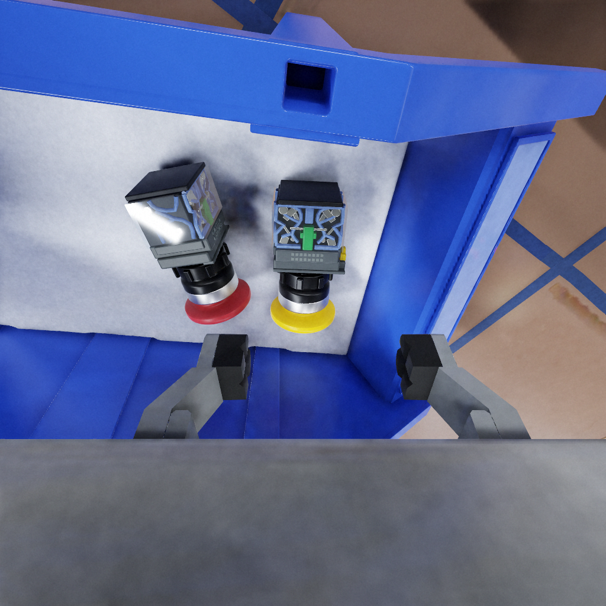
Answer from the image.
Which direction, left or right, aligns the end effector with the red-capped button at (x=186, y=244)? Use a full sentence. -> The red-capped button at (x=186, y=244) is positioned to the gripper's left.
What's the distance to the yellow-capped button at (x=299, y=240) from the camera position? Use a full sentence. -> The range from the camera to the yellow-capped button at (x=299, y=240) is 7.4 inches.
find the forward offset of the red-capped button at (x=186, y=244) from the fingertips along the gripper's pointing direction
Use a full sentence. -> The forward distance from the fingertips along the approach axis to the red-capped button at (x=186, y=244) is 2.2 inches.
Looking down the gripper's axis, how far ahead of the tips is point (x=590, y=387)? Use a full sentence. -> The fingertips would draw level with point (x=590, y=387) after a forward move of 4.7 inches.
What forward distance along the gripper's pointing direction separates the fingertips from point (x=33, y=274)? Use a full sentence. -> The gripper's remaining advance to be level with point (x=33, y=274) is 3.6 inches.
How far do I need to slide sideways to line up with point (x=38, y=234)? Use a full sentence. -> The lateral shift required before the jaws line up with point (x=38, y=234) is 6.3 inches to the left.
